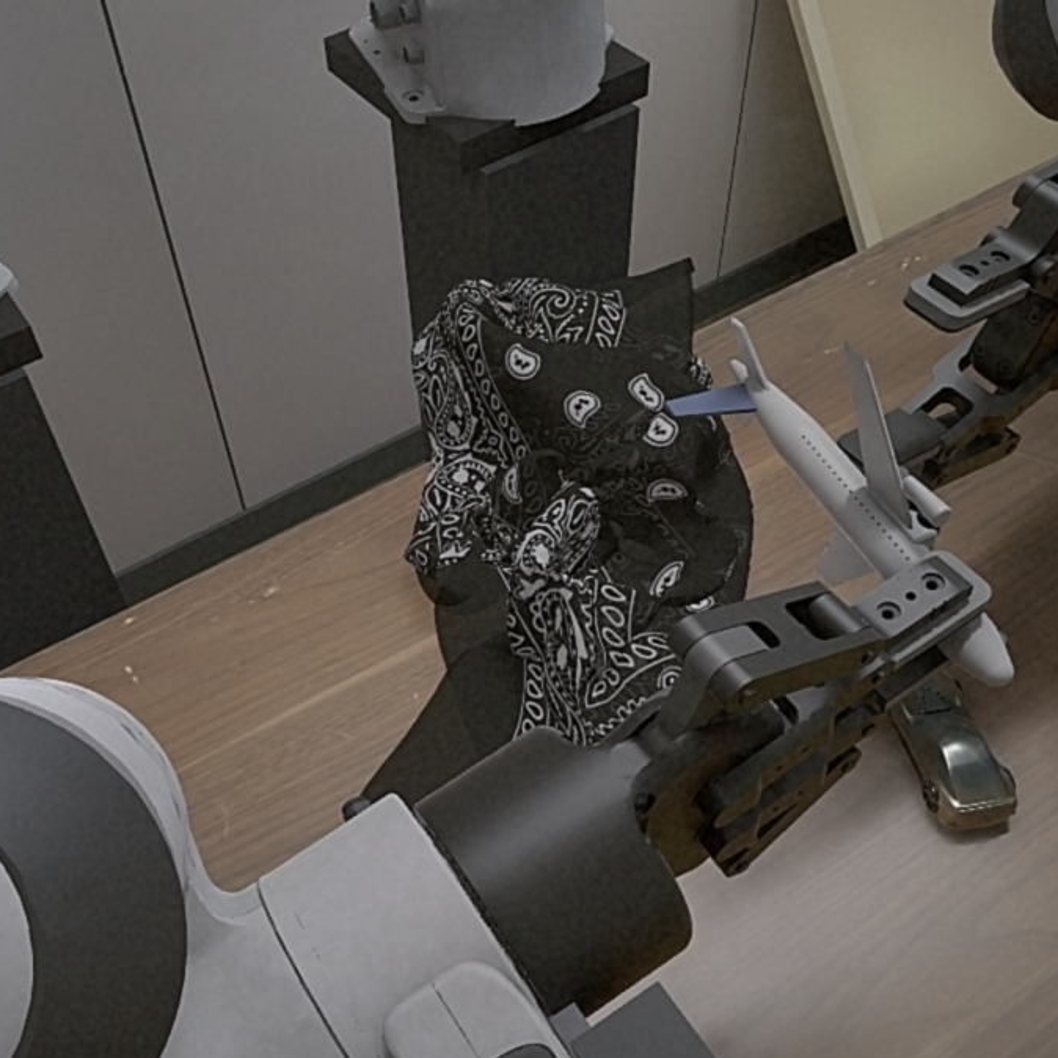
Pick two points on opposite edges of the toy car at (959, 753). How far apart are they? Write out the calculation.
Actual size ≈ 3.2 cm
Endpoints: (918, 777), (984, 739)
Size in pixels = √((984 - 918)² + (777 - 739)²) = 76 px
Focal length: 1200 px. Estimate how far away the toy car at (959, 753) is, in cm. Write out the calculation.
Distance = focal length · actual size / size in pixels = 1200 · 3.2 / 76 = 50.5 cm
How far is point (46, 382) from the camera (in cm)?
147.2
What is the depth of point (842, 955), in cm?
49.4
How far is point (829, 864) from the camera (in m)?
0.519
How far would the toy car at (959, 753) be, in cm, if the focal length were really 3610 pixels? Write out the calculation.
Distance = focal length · actual size / size in pixels = 3610 · 3.2 / 76 = 152.0 cm
